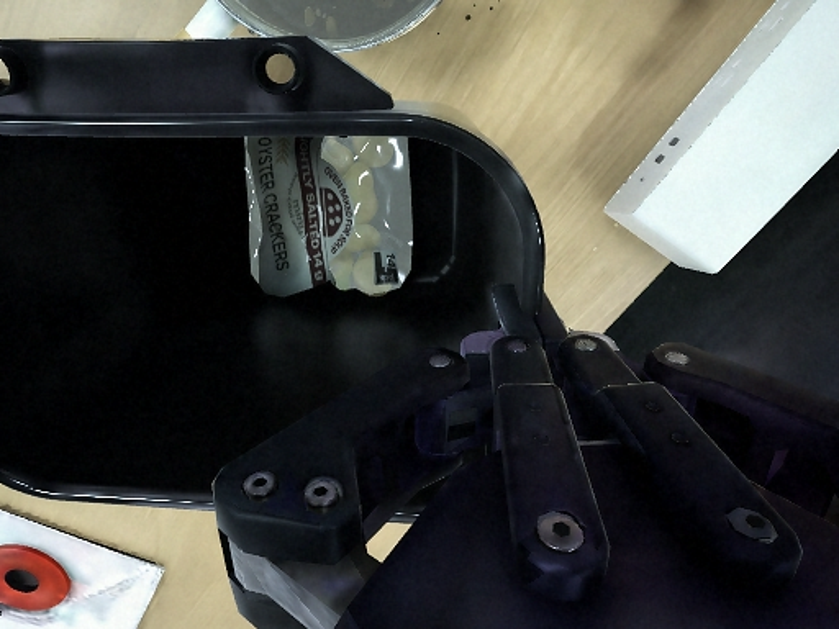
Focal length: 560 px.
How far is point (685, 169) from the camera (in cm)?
35.8
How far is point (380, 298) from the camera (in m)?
0.315
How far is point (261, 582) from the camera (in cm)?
8.8
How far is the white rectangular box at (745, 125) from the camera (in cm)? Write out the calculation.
True span: about 9.0 cm
Edges: (701, 89), (809, 179)
Span in the image = sqrt((809 - 701)^2 + (179 - 89)^2) = 141 px
Depth = focal length * true span / span in the image = 560 * 9.0 / 141 = 35.7 cm
